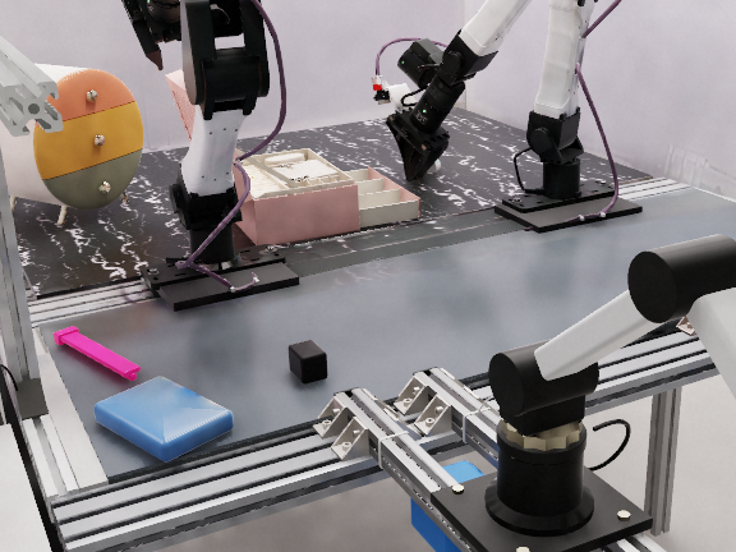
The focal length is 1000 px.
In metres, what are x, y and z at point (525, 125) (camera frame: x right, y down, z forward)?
(0.352, -0.335, 2.227)

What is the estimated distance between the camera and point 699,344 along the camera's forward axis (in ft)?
3.987

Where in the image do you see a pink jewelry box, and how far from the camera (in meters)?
(343, 211), 1.587 meters

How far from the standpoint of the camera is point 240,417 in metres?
1.069

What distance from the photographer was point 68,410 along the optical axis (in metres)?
1.105

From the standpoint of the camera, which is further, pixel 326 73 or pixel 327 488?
pixel 326 73

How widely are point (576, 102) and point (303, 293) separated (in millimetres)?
590

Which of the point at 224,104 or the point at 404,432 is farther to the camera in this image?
the point at 224,104

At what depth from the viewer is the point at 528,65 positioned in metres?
2.158

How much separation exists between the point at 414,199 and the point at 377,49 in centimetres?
79.7

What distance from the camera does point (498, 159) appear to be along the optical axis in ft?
6.504

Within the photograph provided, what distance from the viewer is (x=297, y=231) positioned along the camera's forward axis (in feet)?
5.148

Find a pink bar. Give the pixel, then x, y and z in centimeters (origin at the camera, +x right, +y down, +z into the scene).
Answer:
(63,335), at (-37.6, 7.3, 124.5)

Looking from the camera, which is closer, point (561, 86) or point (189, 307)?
point (189, 307)

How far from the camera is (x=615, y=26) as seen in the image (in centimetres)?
185.5

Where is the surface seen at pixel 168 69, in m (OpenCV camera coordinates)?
(-0.421, -0.435, 2.119)

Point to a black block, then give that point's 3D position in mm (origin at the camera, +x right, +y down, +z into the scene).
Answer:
[308,363], at (-66, 98, 1121)

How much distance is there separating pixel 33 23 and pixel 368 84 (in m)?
0.763

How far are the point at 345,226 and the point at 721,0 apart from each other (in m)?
0.723

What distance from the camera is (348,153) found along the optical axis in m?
2.061

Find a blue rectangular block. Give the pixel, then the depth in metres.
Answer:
(153,423), 1.015 metres
